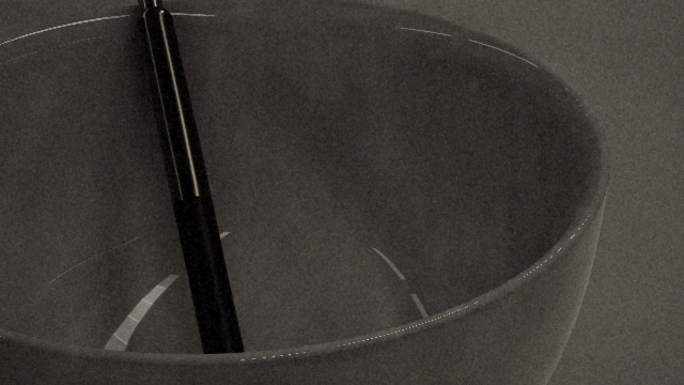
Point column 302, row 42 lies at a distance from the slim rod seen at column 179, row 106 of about 40 millimeters.
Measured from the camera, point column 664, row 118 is 573 millimeters away.
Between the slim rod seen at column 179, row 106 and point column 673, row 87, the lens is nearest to the slim rod seen at column 179, row 106.
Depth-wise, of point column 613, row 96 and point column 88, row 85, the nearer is point column 88, row 85.
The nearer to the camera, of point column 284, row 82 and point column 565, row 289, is point column 565, row 289.
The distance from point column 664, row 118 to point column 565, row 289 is 224 millimeters.
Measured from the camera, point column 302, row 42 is 453 millimeters away.
